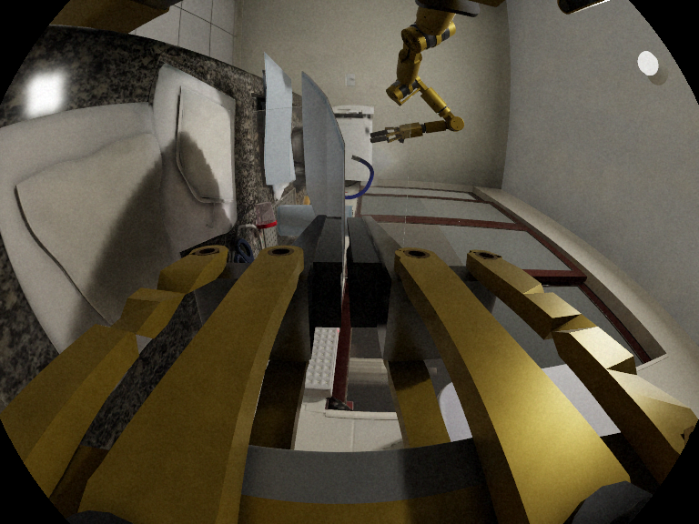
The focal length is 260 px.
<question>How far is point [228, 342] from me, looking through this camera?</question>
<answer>It's 26 millimeters away.</answer>
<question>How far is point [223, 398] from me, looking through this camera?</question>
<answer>It's 18 millimeters away.</answer>
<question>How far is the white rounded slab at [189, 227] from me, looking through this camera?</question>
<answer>It's 357 millimeters away.</answer>
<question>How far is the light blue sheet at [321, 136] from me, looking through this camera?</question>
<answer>It's 268 millimeters away.</answer>
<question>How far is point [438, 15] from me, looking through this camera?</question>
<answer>It's 441 millimeters away.</answer>
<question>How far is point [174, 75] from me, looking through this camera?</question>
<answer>It's 249 millimeters away.</answer>
